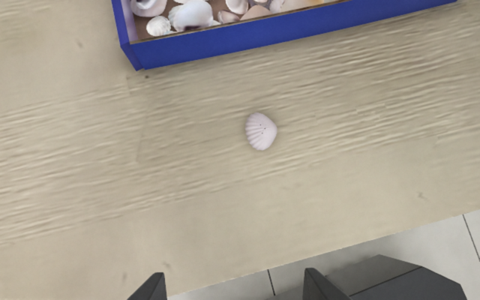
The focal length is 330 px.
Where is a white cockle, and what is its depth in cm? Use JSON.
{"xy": [154, 27], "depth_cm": 25.3}
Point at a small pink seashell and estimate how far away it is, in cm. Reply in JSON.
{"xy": [262, 136], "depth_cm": 24.0}
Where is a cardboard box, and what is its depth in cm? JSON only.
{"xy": [243, 38], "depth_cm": 23.9}
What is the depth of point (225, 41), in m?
0.237
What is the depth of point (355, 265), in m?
0.889
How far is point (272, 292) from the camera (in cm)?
92.6
